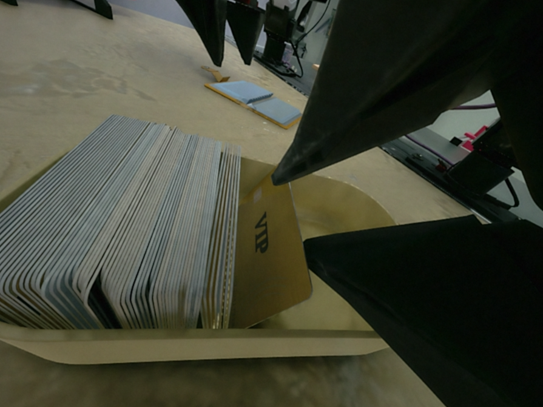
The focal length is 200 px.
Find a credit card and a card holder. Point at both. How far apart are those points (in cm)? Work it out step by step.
Credit card: pixel (232, 268), depth ≈ 6.2 cm
Card holder: pixel (278, 116), depth ≈ 31.2 cm
Offset in the image plane ≈ 14.2 cm
Depth offset = 31.2 - 6.2 = 25.0 cm
Straight-line distance = √(offset in the image plane² + depth offset²) = √(14.2² + 25.0²) = 28.8 cm
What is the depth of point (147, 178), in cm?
7.6
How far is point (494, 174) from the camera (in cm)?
30.5
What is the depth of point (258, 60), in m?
0.626
